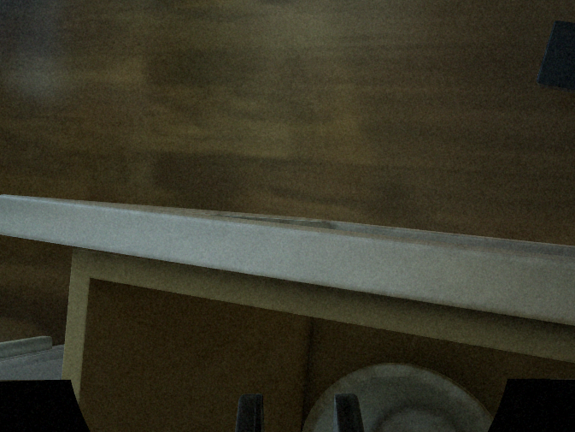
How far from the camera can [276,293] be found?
0.849ft

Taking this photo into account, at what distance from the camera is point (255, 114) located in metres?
1.082

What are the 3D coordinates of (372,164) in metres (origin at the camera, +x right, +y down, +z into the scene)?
(0.124, -0.074, 0.989)

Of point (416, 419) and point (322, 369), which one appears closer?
point (416, 419)

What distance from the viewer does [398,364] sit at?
0.427 m

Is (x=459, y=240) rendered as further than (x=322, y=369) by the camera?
No

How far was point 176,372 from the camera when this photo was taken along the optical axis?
0.366 meters

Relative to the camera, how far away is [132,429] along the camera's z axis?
0.338 m

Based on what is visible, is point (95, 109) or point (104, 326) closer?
point (104, 326)

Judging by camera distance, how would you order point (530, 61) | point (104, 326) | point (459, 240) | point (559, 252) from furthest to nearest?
point (530, 61) > point (459, 240) > point (559, 252) > point (104, 326)

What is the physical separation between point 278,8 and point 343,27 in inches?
4.65

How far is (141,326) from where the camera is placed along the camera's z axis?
0.337 m

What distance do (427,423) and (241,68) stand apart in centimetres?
75.5

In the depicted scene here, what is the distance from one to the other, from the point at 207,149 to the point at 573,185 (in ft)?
1.843

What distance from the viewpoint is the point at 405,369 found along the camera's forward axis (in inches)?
16.72

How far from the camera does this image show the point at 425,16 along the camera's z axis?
961mm

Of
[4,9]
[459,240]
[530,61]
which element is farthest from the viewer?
[4,9]

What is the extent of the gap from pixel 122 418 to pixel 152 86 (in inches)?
36.19

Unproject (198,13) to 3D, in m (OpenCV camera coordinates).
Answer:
(-0.147, -0.336, 1.139)

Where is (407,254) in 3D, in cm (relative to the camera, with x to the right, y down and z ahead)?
(3.8, 1.2, 21.8)

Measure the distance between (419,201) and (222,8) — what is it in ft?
1.504

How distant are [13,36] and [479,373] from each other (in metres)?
1.195

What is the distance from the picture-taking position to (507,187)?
2.958ft
